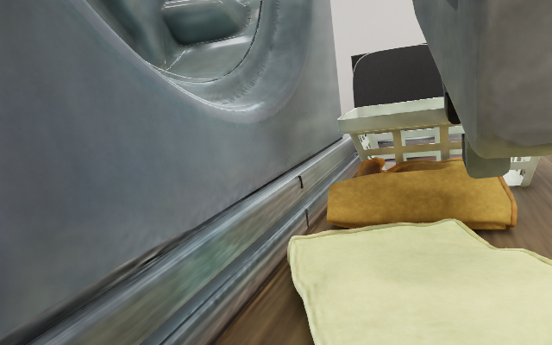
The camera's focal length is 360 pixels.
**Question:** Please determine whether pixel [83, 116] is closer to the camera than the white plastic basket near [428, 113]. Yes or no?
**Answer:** Yes

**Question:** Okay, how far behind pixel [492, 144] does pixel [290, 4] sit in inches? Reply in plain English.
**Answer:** The distance from the camera to pixel [290, 4] exceeds that to pixel [492, 144] by 8 inches.

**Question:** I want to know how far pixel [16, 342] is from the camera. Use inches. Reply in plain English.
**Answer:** Pixel [16, 342] appears at a camera distance of 3 inches.

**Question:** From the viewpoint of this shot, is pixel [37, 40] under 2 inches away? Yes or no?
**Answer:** No

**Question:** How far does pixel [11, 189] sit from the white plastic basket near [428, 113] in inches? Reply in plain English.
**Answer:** Pixel [11, 189] lies at a distance from the white plastic basket near [428, 113] of about 9 inches.

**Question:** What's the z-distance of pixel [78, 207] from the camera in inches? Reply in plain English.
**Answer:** From the look of it, pixel [78, 207] is 4 inches from the camera.

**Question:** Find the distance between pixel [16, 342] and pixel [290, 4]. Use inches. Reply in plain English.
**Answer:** From pixel [16, 342] to pixel [290, 4] it is 11 inches.

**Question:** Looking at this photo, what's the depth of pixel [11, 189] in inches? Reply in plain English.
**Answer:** The estimated depth of pixel [11, 189] from the camera is 3 inches.

